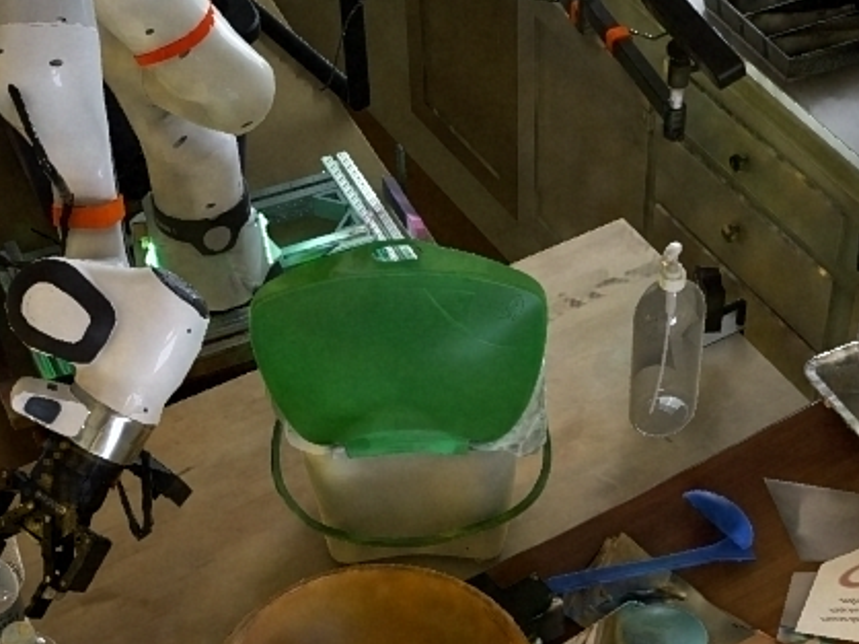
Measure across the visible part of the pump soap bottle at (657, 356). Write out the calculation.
Real size ≈ 8.2 cm
Opposite edges: (631, 355), (700, 360)
Size in the image = √((700 − 631)² + (360 − 355)²) = 69 px
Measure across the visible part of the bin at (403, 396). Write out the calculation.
Real size ≈ 24.3 cm
Opposite edges: (277, 405), (531, 398)
Size in the image = √((531 − 277)² + (405 − 398)²) = 254 px
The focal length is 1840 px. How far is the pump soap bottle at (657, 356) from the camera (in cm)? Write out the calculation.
Distance = focal length × real size ÷ size in the image = 1840 × 8.2 ÷ 69 = 218.7 cm
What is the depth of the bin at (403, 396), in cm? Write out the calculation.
Distance = focal length × real size ÷ size in the image = 1840 × 24.3 ÷ 254 = 176.0 cm
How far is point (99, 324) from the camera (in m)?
1.72
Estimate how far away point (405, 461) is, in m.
1.88
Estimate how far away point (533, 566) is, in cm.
181.9
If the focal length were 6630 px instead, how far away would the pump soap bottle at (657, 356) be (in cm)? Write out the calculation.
Distance = focal length × real size ÷ size in the image = 6630 × 8.2 ÷ 69 = 787.9 cm
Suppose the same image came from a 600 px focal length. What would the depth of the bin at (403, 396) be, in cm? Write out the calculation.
Distance = focal length × real size ÷ size in the image = 600 × 24.3 ÷ 254 = 57.4 cm
